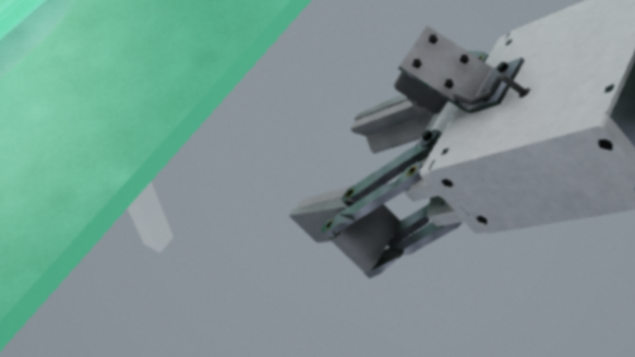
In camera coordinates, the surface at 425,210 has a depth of thirty-nine centimetres.
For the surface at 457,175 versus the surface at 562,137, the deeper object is the surface at 457,175.
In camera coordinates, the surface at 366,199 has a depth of thirty-seven centimetres.
